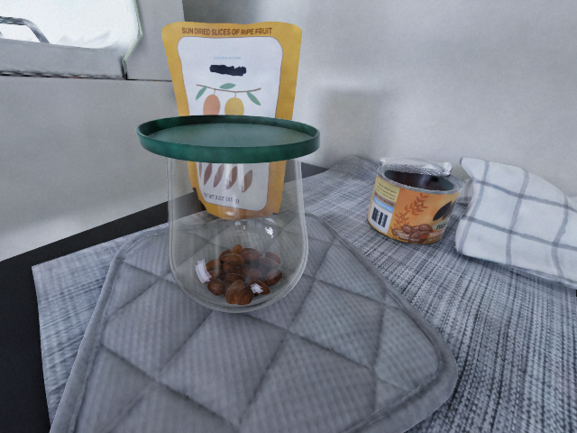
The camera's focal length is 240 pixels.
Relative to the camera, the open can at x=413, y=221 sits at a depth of 24.6 cm.
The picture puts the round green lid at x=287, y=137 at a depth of 13.3 cm.
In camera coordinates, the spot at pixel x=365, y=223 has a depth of 29.5 cm.
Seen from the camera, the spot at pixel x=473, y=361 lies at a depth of 15.2 cm.
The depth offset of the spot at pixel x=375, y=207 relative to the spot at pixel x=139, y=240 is 5.1 cm.
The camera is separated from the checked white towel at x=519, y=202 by 24.4 cm.
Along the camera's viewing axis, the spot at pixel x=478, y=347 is 16.0 cm out.
